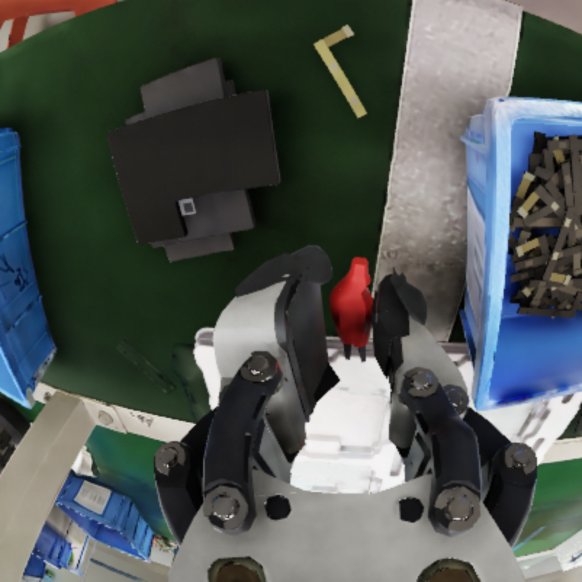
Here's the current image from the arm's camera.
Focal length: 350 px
camera proximity the flat black panel near column 201, row 164 vs the surface at column 158, row 439	flat black panel near column 201, row 164
the surface at column 392, row 277 vs the surface at column 366, row 484 closest	surface at column 392, row 277
camera-to-surface at column 103, row 22 distance (inches)	5.1
range to the surface at column 380, row 90 (inches)	5.1
nearer the camera, the surface at column 74, row 335 or the surface at column 396, row 369	surface at column 396, row 369
